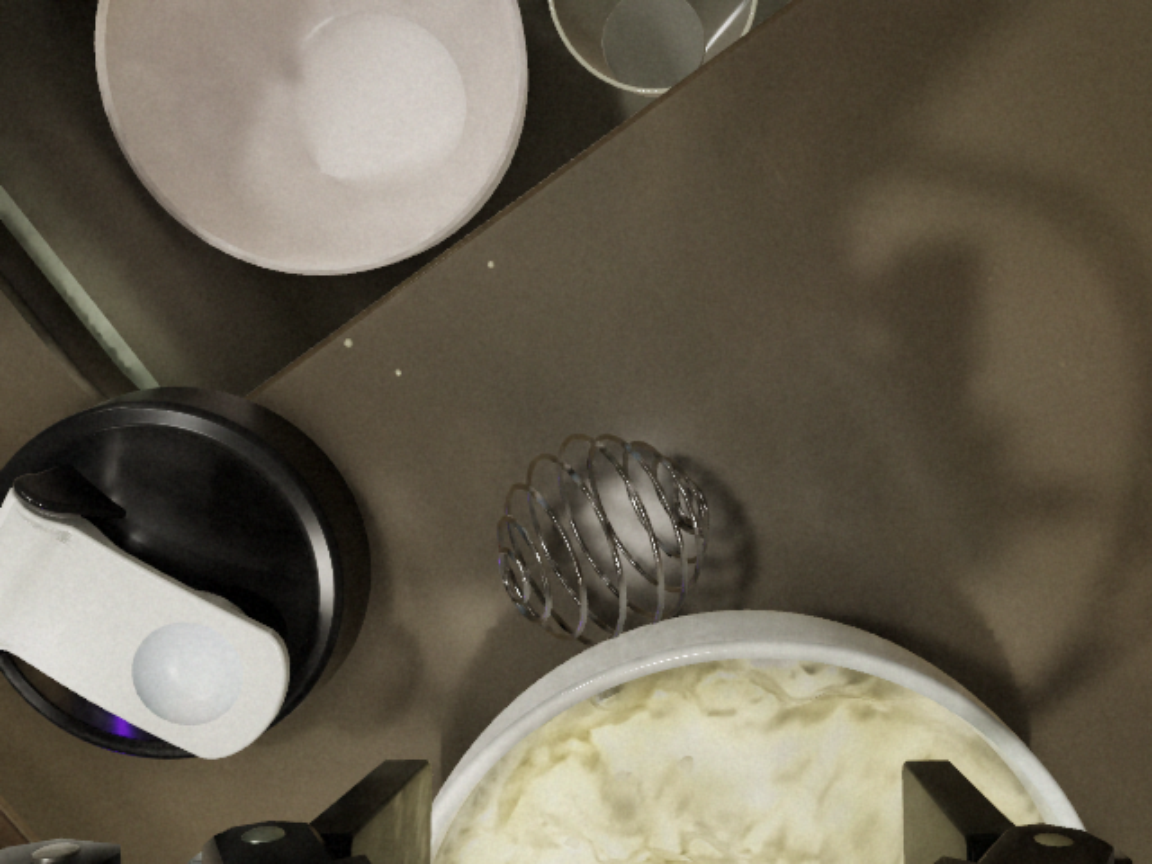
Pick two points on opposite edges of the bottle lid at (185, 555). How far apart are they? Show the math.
True size ≈ 9.0 cm
Endpoints: (185, 387), (185, 757)
Size in the image = 757 − 387 = 370 px
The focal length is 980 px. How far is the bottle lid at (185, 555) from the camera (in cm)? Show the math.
Distance = focal length × true size ÷ size in the image = 980 × 9.0 ÷ 370 = 23.8 cm
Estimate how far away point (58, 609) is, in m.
0.221
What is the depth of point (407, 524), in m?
0.269
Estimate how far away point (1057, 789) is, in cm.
21.1
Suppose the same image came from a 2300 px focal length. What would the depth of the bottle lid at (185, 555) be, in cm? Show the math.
Distance = focal length × true size ÷ size in the image = 2300 × 9.0 ÷ 370 = 55.9 cm
